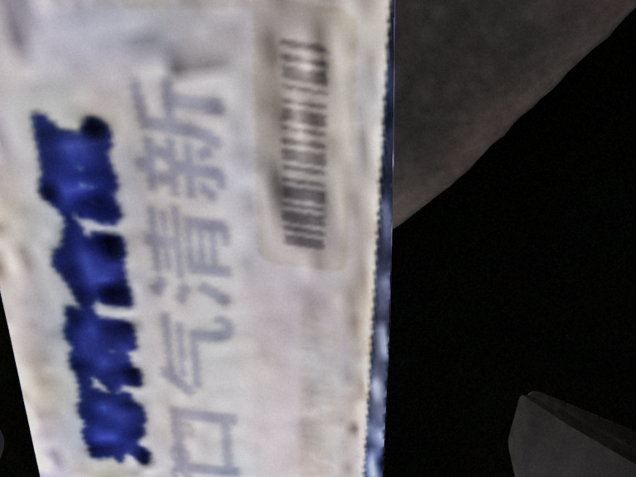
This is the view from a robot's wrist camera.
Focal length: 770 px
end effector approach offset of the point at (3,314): 6 in
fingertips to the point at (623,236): 7 in
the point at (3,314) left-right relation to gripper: Left
